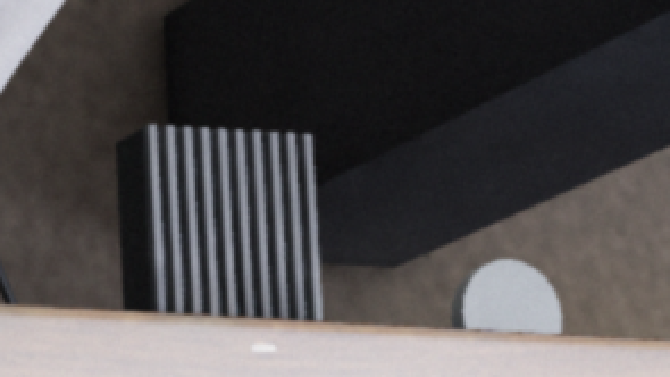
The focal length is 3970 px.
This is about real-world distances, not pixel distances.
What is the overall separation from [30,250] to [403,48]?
0.298m

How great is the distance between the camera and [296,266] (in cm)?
185.8

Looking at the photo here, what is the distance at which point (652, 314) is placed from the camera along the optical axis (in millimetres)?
2373

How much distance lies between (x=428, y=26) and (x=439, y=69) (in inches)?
1.02

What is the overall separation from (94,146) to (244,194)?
15.19 inches

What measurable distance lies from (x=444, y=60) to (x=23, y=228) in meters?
0.335

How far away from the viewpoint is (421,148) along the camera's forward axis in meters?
2.010

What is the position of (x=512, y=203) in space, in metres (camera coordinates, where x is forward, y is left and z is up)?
(2.147, -0.096, -0.008)

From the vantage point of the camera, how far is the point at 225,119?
2.184 metres

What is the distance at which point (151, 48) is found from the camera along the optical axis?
2.258 metres

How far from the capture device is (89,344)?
48.56 inches

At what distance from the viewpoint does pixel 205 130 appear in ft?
6.078

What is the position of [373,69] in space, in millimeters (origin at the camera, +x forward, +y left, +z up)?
(2031, -20, 61)

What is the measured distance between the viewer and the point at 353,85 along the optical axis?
2.050m

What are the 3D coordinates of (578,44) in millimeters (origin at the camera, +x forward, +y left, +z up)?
(1848, -113, 67)

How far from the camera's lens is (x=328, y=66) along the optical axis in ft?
6.812
